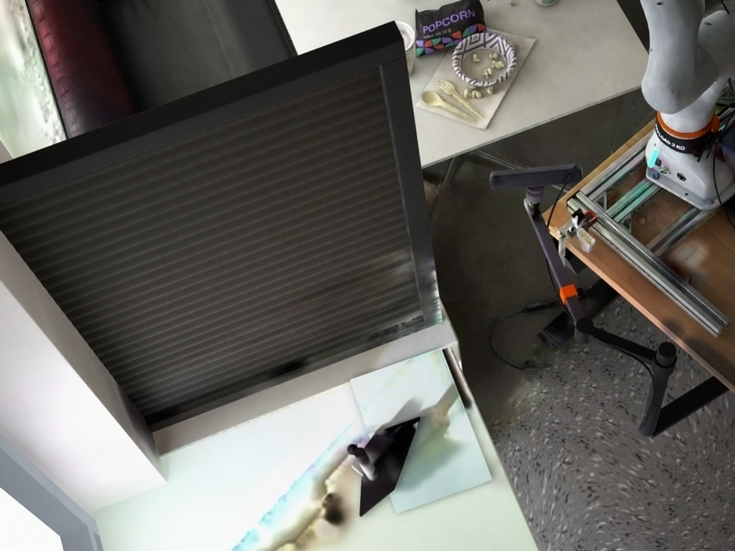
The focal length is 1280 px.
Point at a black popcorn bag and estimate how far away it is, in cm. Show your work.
Location: (436, 32)
Edge pixels: (416, 32), (484, 20)
Size in pixels = √((484 - 416)² + (32 - 20)²) = 69 px
Real size ≈ 16.5 cm
Distance from the camera = focal length · real size / size in pixels = 1280 · 16.5 / 69 = 306.1 cm
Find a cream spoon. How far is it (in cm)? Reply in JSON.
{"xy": [432, 98], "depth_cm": 301.4}
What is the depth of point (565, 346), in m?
3.498
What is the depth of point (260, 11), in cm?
351.9
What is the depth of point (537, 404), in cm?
343.2
